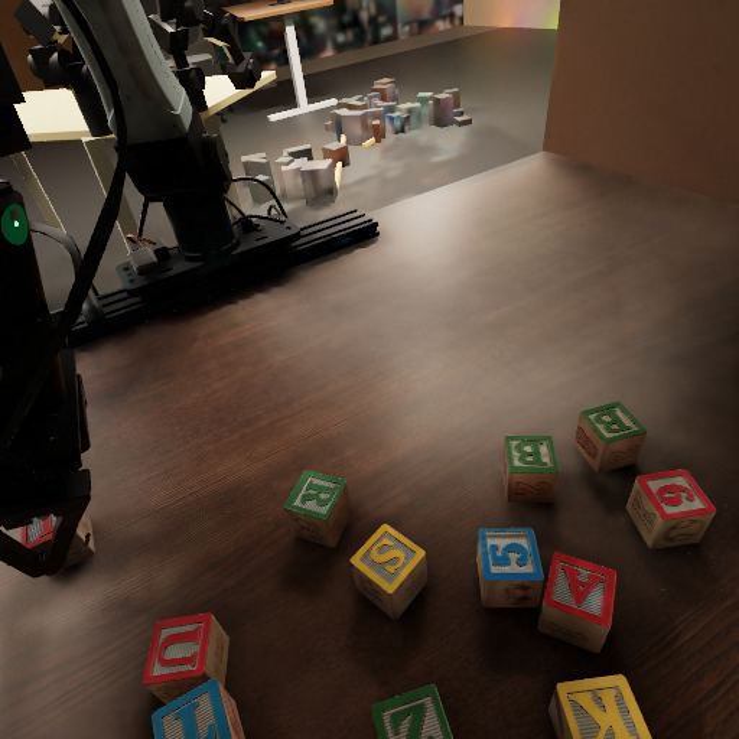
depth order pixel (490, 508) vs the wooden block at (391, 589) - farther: pixel (490, 508)
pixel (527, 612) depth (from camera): 26.9 centimeters
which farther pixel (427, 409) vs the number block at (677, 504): pixel (427, 409)
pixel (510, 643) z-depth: 25.8 centimeters
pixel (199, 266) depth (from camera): 53.6 centimeters
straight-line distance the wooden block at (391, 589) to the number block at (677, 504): 16.2 centimeters
